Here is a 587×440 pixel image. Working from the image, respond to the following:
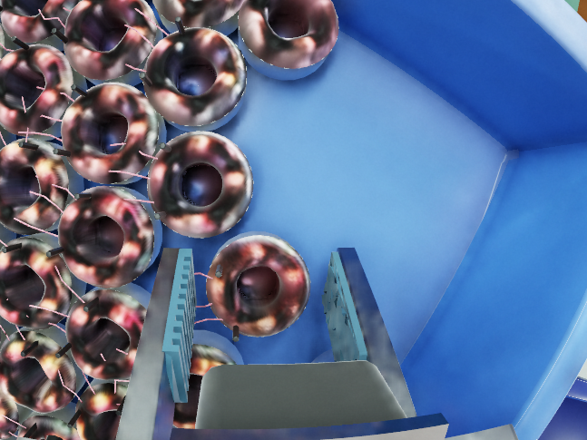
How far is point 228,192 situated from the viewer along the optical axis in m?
0.127

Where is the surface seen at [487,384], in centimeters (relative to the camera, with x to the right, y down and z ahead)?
(6.6, 5.4, 12.1)

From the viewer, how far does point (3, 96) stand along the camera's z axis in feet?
0.384

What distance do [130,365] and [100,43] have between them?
12.1 centimetres

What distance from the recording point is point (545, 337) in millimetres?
109

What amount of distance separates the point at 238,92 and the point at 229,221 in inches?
1.67

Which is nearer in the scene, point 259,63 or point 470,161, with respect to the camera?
point 259,63

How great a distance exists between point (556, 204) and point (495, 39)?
62 mm

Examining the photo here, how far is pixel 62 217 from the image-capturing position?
121 millimetres

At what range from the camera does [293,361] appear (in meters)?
0.162

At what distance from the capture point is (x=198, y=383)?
0.153 metres

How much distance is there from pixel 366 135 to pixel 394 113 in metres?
0.016

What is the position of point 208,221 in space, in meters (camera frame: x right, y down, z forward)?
(-0.027, 0.001, 0.127)

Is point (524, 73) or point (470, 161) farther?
point (470, 161)

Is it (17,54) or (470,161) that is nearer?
(17,54)

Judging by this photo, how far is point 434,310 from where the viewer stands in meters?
0.168

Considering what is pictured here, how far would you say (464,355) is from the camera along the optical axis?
139 millimetres

